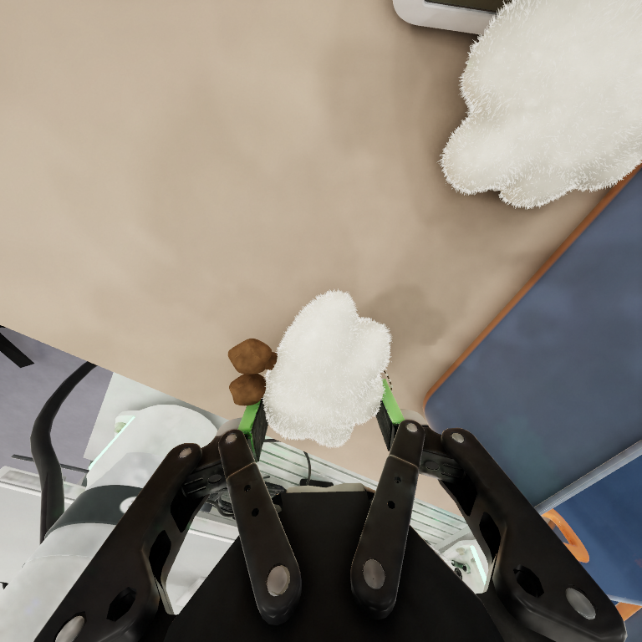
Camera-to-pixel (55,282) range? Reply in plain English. Approximately 148 millimetres.
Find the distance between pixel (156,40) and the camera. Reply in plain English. About 103 millimetres from the camera.
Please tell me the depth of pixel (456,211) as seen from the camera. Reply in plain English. Looks like 135 millimetres.
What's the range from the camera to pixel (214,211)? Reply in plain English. 132 millimetres or so.
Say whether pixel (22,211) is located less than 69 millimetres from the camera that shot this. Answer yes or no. no
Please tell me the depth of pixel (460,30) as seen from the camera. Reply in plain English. Close to 101 millimetres.
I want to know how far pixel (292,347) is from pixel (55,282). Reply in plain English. Around 173 millimetres, point to point.
